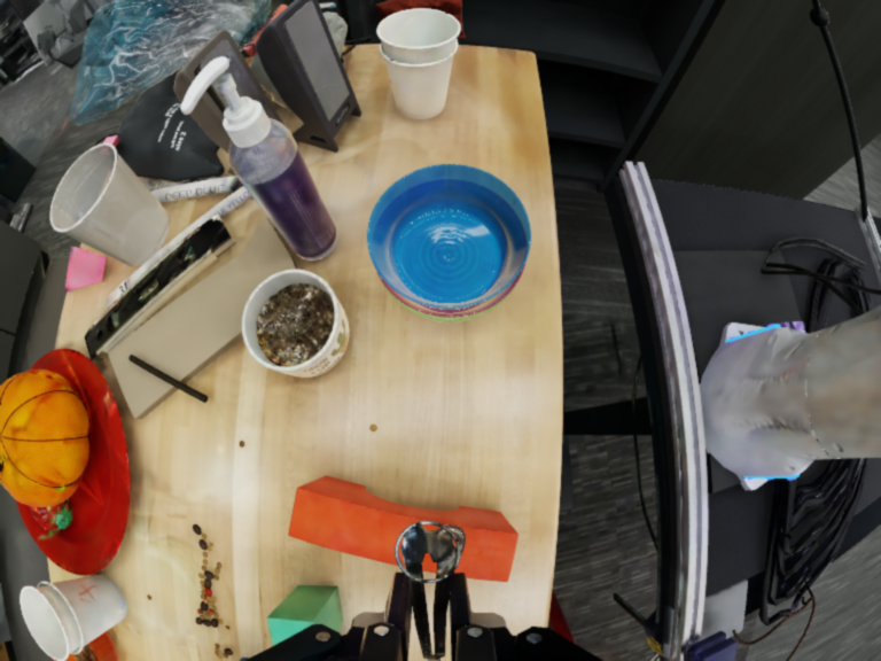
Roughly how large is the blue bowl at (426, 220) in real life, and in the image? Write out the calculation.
True size: about 12.0 cm
Edge pixels: (367, 236), (531, 236)
Size in the image = 531 - 367 = 164 px
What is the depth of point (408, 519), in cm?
23.5
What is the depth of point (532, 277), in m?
0.357
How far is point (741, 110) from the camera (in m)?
0.892
